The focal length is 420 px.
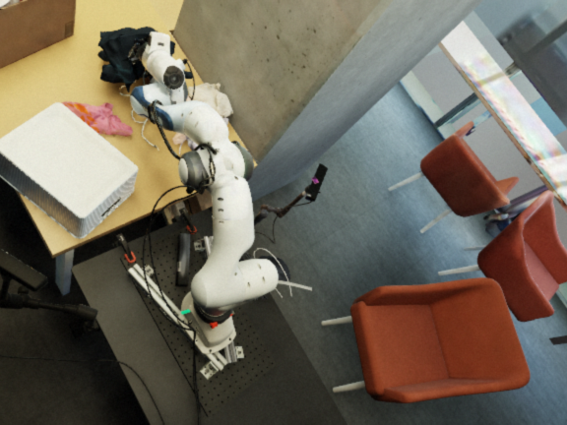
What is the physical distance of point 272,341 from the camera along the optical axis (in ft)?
5.196

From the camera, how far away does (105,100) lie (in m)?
1.665

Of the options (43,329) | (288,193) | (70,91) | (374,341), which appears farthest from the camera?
(288,193)

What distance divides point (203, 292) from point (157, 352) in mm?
445

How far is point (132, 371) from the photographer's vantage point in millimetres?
1320

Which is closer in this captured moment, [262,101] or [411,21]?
[411,21]

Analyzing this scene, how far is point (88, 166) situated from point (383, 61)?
1.148 metres

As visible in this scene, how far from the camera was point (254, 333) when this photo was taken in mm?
1553

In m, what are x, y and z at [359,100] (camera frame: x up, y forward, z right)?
(0.515, 1.984, 0.349)

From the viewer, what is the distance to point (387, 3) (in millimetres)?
1198

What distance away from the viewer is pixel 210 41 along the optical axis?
5.874 feet

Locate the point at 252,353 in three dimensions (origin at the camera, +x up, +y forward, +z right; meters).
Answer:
(-0.508, 1.517, -0.113)

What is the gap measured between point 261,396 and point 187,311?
0.425 metres

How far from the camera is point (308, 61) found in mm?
1456

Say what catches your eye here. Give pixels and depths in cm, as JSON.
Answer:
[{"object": "chair", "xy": [398, 320], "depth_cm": 226.4}, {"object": "white organization bin", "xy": [84, 166], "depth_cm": 136.0}]

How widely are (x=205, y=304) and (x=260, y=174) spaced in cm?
112.1

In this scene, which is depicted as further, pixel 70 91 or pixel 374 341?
pixel 374 341

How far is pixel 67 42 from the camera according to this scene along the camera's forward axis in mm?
1691
